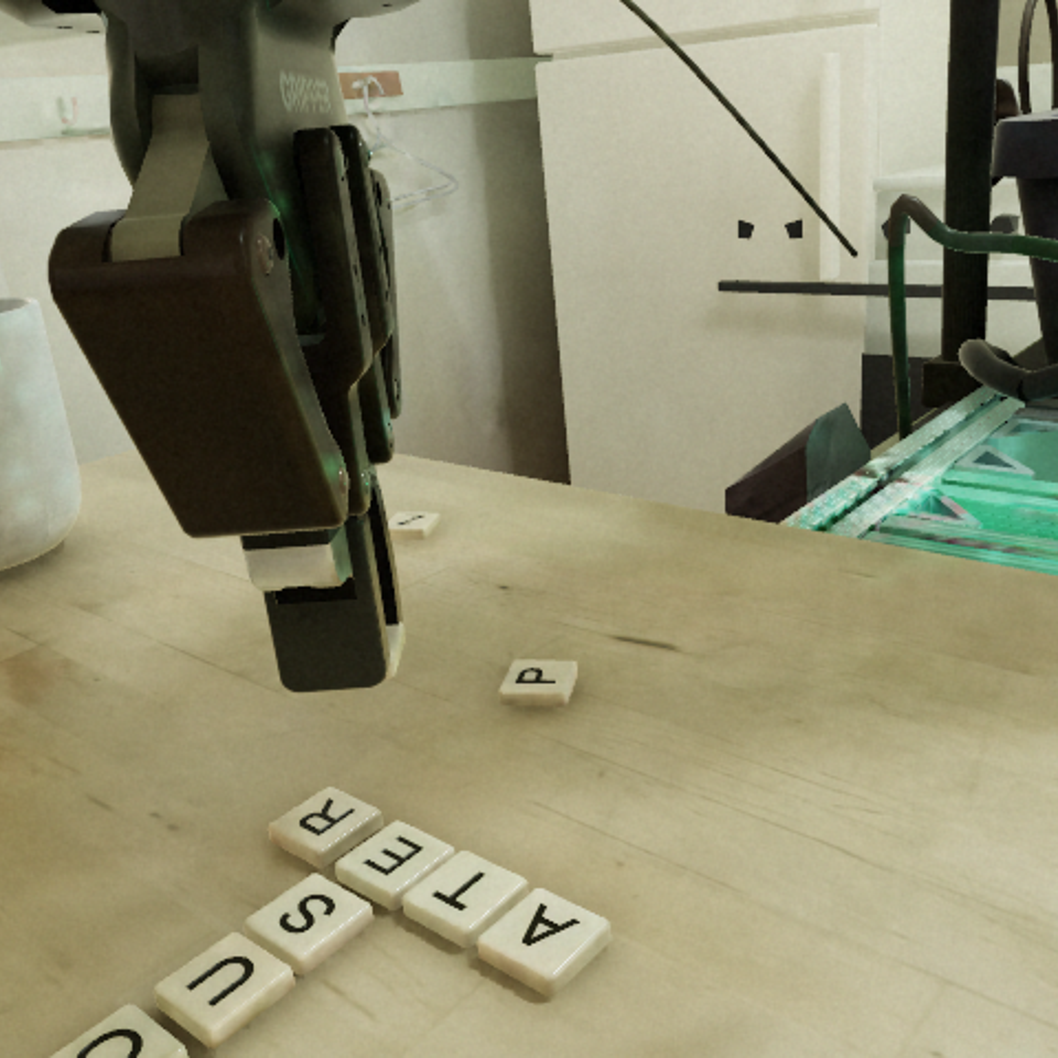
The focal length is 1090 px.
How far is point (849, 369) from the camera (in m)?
2.00
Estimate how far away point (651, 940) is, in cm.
21.2
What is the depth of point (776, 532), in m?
0.40
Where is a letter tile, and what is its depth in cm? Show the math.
Location: (547, 940)
Edge pixels: (508, 974), (579, 906)
Span in the image = sqrt((579 - 508)**2 + (974 - 906)**2) = 98 px
True span ~ 1.9 cm
Distance = focal length * true span / span in the image = 1090 * 1.9 / 98 = 21.1 cm
